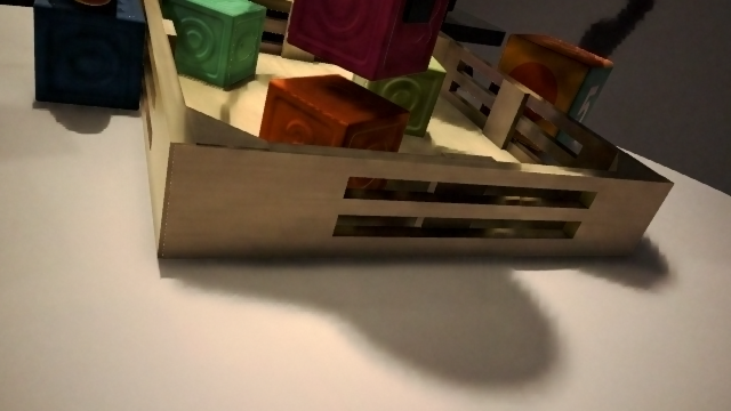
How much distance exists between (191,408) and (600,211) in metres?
0.240

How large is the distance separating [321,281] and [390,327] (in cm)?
3.6

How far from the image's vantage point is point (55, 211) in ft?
0.753

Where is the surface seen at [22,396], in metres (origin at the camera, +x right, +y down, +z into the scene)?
(-0.098, 0.054, 0.156)

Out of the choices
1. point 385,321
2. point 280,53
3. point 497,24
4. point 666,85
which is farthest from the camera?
point 497,24

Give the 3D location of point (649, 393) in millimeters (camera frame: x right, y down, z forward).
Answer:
(121, 80, 234)

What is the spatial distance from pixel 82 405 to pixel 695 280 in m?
0.339

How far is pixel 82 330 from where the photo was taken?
0.595 ft

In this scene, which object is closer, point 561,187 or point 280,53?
point 561,187

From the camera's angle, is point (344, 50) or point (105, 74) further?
point (105, 74)

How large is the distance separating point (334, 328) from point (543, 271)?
138mm

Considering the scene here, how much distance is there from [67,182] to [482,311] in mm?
198

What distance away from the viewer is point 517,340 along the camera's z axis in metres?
0.240

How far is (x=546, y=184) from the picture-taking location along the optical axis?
0.280 m

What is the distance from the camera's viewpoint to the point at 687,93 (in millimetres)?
1183

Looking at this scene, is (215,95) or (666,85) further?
(666,85)

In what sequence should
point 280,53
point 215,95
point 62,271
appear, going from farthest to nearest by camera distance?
point 280,53, point 215,95, point 62,271

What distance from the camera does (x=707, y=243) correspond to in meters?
0.398

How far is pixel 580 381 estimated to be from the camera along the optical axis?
0.747ft

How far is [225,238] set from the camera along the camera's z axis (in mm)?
227

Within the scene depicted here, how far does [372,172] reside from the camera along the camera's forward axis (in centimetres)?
23.6

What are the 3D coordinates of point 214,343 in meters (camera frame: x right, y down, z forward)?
(-0.053, 0.048, 0.192)

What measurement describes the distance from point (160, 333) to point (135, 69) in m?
0.187
